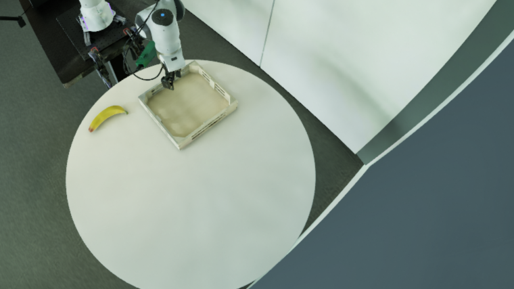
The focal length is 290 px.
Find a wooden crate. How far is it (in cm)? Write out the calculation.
Position in the image: (200, 107)
Edges: (157, 124), (217, 80)
Apparent span = √((217 - 157)² + (124 - 80)²) = 74 px
Actual span ≈ 30.6 cm
Distance = focal length · actual span / apparent span = 290 · 30.6 / 74 = 119.9 cm
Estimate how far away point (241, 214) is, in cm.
100.3
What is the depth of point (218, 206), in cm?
101.5
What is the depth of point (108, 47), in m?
1.272
